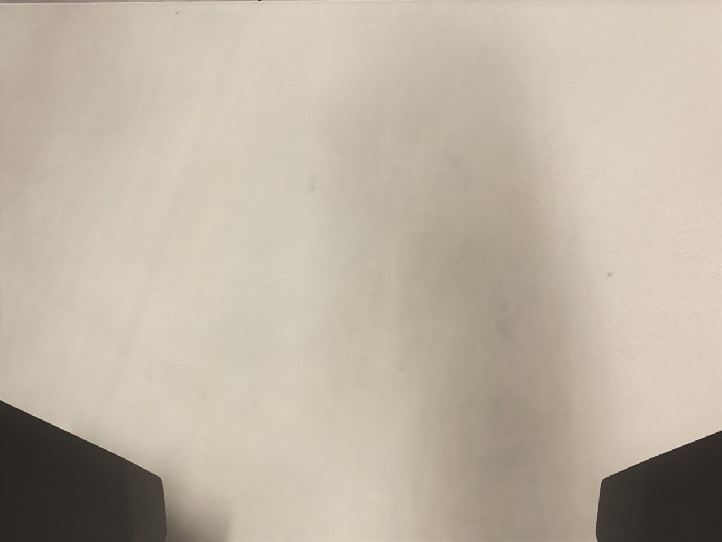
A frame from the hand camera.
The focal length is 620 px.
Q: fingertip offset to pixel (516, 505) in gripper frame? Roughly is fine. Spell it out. Eight centimetres to the right, thirteen centimetres down and eighteen centimetres forward
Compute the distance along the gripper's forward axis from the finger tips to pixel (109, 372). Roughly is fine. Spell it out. Twenty-three centimetres
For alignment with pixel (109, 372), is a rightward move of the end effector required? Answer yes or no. No
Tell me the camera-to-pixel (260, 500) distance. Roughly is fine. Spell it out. Thirty-two centimetres
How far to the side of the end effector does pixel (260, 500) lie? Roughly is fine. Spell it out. Five centimetres to the left
